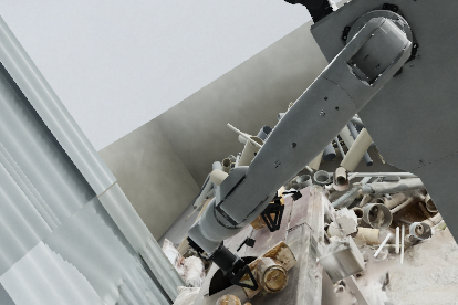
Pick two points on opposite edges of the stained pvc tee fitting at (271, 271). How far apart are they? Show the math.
Real size: about 18.3 cm
Edges: (244, 292), (294, 255)
Apparent size = sqrt((294 - 244)^2 + (292 - 255)^2) = 62 px
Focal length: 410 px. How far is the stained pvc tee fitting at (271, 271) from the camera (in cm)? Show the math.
Depth = focal length * real size / apparent size = 410 * 18.3 / 62 = 121.0 cm
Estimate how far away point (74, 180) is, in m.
2.00
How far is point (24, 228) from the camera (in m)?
1.52
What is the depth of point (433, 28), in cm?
96.3
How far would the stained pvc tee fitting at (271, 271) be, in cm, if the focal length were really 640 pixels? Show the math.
Depth = focal length * real size / apparent size = 640 * 18.3 / 62 = 188.9 cm
